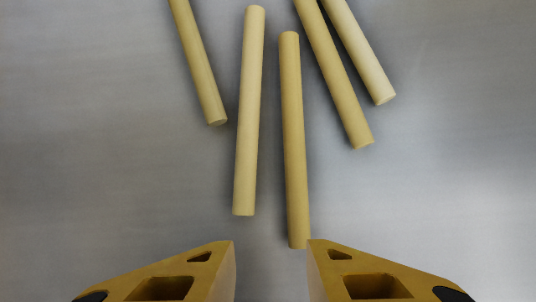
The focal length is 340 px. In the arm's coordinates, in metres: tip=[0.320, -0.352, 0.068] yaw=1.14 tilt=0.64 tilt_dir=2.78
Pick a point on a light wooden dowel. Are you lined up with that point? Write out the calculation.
Light wooden dowel: pixel (249, 143)
Where the gripper would land if lowered straight down: (277, 236)
Error right in the picture ≈ -0.009 m
Error up in the picture ≈ 0.039 m
Picture right, in the arm's axes = (cos(yaw), sin(yaw)) = (cos(1.14), sin(1.14)) = (0.418, 0.909)
Picture up, in the arm's axes = (-sin(yaw), cos(yaw)) = (-0.909, 0.418)
Move = error right · picture right + error up · picture up = -0.009 · (0.418, 0.909) + 0.039 · (-0.909, 0.418) = (-0.039, 0.008) m
New position = tip + move = (0.320, -0.352) + (-0.039, 0.008) = (0.281, -0.344) m
Distance to move = √((-0.039)² + 0.008²) = 0.040 m
Lined up (within 0.02 m)? 0.040 ≥ 0.02, so no
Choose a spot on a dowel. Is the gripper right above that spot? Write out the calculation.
Dowel: pixel (296, 148)
Where the gripper would land if lowered straight down: (277, 236)
Error right in the picture ≈ 0.010 m
Error up in the picture ≈ 0.035 m
Picture right, in the arm's axes = (cos(yaw), sin(yaw)) = (cos(1.14), sin(1.14)) = (0.418, 0.909)
Picture up, in the arm's axes = (-sin(yaw), cos(yaw)) = (-0.909, 0.418)
Move = error right · picture right + error up · picture up = 0.010 · (0.418, 0.909) + 0.035 · (-0.909, 0.418) = (-0.028, 0.024) m
New position = tip + move = (0.320, -0.352) + (-0.028, 0.024) = (0.292, -0.328) m
Distance to move = √((-0.028)² + 0.024²) = 0.037 m
Lined up (within 0.02 m)? 0.037 ≥ 0.02, so no
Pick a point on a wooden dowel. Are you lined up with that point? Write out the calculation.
Wooden dowel: pixel (198, 73)
Where the gripper would land if lowered straight down: (277, 236)
Error right in the picture ≈ -0.031 m
Error up in the picture ≈ 0.070 m
Picture right, in the arm's axes = (cos(yaw), sin(yaw)) = (cos(1.14), sin(1.14)) = (0.418, 0.909)
Picture up, in the arm's axes = (-sin(yaw), cos(yaw)) = (-0.909, 0.418)
Move = error right · picture right + error up · picture up = -0.031 · (0.418, 0.909) + 0.070 · (-0.909, 0.418) = (-0.077, 0.001) m
New position = tip + move = (0.320, -0.352) + (-0.077, 0.001) = (0.243, -0.351) m
Distance to move = √((-0.077)² + 0.001²) = 0.077 m
Lined up (within 0.02 m)? 0.077 ≥ 0.02, so no
